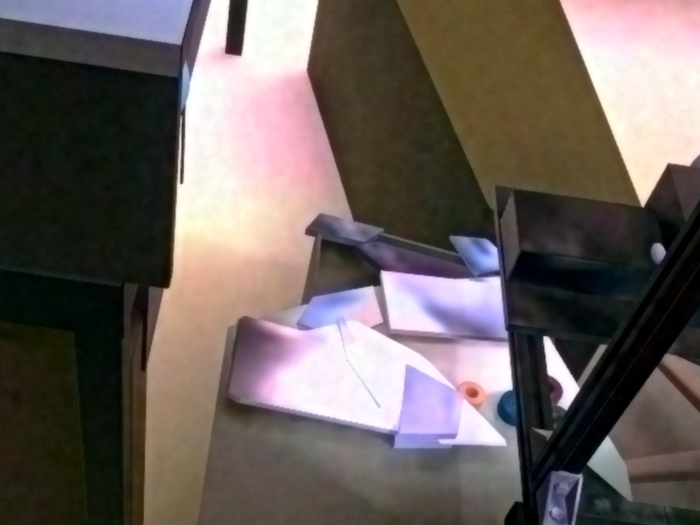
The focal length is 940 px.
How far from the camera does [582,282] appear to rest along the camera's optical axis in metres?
0.717

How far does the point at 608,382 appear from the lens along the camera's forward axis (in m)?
0.516

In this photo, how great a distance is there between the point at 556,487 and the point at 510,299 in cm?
16.7

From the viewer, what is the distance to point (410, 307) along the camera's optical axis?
1.009m

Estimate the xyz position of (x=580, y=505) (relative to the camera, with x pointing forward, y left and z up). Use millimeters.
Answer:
(620, -151, -161)

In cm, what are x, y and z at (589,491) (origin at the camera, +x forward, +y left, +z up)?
(63.0, -15.9, -15.3)

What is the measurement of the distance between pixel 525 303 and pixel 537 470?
14.3cm

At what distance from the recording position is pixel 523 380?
0.665 meters

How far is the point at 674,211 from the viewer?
723mm

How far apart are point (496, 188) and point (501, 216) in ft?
0.113

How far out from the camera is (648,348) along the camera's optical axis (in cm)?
50.3

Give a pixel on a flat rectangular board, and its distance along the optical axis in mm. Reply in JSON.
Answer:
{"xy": [422, 297], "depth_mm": 1022}

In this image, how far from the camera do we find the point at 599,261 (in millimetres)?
703

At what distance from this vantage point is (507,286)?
717 millimetres
